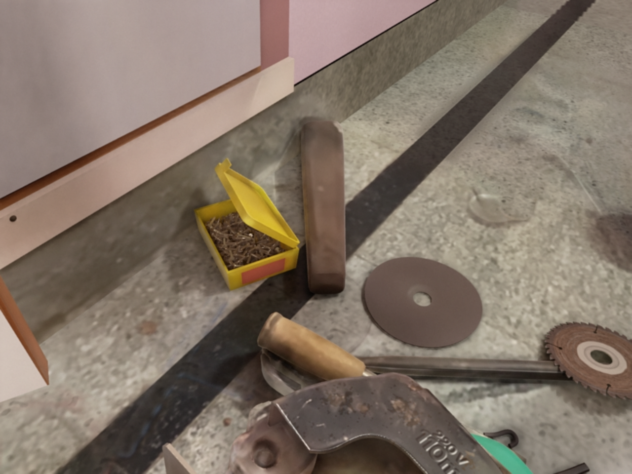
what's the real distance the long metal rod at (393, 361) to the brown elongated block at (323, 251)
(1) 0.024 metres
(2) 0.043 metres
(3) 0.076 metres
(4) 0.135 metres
4
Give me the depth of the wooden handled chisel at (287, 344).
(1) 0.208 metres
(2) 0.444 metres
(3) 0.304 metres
2
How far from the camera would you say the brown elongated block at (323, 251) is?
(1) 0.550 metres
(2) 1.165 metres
1
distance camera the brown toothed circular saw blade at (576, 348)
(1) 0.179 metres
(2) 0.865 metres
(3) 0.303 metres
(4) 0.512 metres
4
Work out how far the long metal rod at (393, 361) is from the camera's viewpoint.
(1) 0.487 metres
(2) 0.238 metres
1
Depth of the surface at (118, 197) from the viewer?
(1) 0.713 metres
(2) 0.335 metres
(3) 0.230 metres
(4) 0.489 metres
4
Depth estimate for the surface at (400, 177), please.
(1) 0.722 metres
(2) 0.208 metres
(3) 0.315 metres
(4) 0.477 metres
1
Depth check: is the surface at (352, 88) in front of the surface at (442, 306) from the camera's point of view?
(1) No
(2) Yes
1
